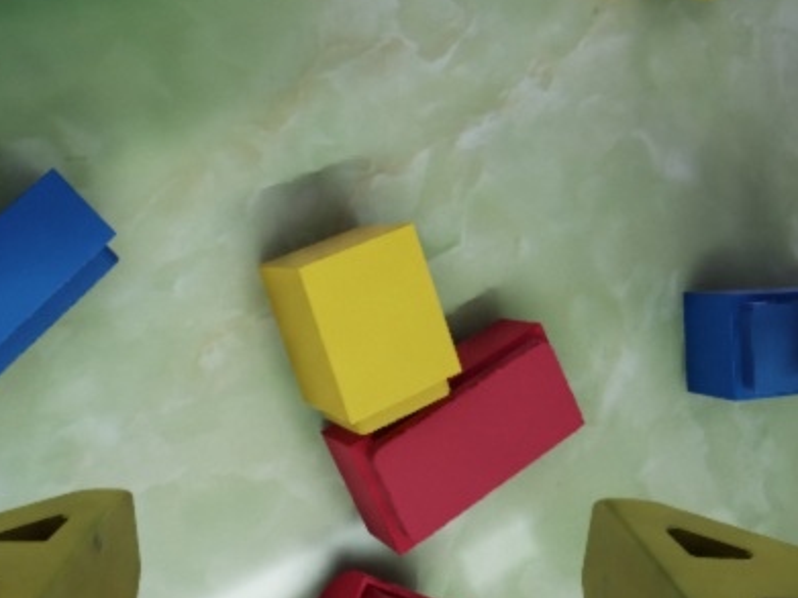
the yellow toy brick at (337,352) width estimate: 42 millimetres
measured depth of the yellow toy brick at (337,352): 200 millimetres
